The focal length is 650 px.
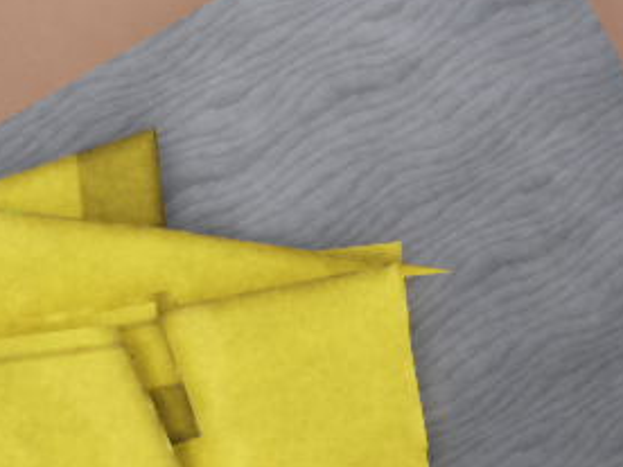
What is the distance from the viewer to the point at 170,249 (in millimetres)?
207

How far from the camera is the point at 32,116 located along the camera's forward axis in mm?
202

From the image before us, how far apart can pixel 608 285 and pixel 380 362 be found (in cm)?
9.3

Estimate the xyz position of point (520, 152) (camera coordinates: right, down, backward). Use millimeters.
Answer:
(71, -29, -254)

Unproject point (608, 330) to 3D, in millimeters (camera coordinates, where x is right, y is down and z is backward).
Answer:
(103, 35, -264)

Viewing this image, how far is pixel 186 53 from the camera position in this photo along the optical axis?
0.218 metres

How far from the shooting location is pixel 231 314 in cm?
21.0

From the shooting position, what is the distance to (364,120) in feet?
0.778

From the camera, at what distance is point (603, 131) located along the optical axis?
264mm

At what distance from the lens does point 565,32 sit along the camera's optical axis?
0.260m

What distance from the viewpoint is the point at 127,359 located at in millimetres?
185

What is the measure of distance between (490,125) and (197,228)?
0.367 feet

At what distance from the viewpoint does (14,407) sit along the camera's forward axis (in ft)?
0.576

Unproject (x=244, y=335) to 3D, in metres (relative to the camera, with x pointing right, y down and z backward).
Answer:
(-0.023, 0.033, -0.212)
